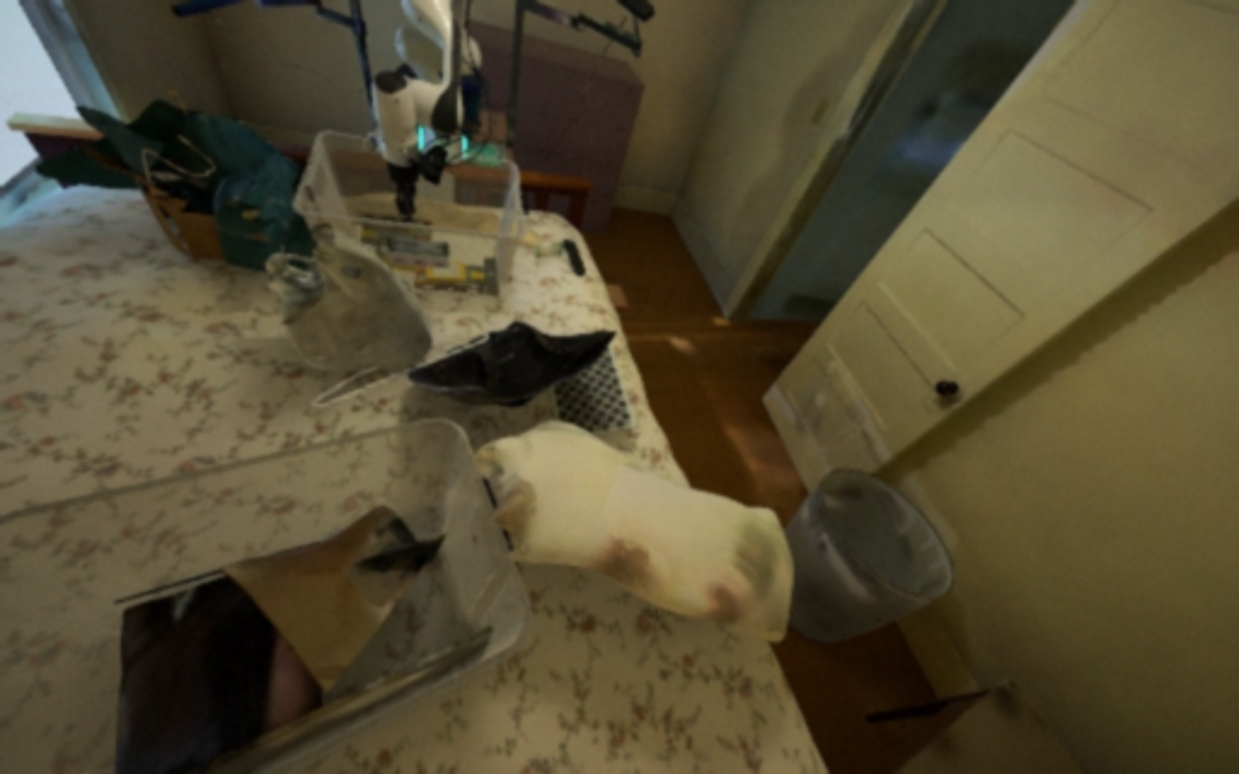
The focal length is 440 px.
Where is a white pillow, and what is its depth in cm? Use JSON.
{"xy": [623, 521], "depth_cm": 76.4}
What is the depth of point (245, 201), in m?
1.016
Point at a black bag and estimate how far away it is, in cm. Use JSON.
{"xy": [492, 376], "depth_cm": 96.1}
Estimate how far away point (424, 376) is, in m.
1.023
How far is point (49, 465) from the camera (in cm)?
80.9
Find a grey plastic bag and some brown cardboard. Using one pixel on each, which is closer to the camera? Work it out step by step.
Grey plastic bag: pixel (337, 332), depth: about 97.0 cm
Brown cardboard: pixel (301, 588), depth: about 61.3 cm
Comparison: 61.3 < 97.0
Closer: brown cardboard
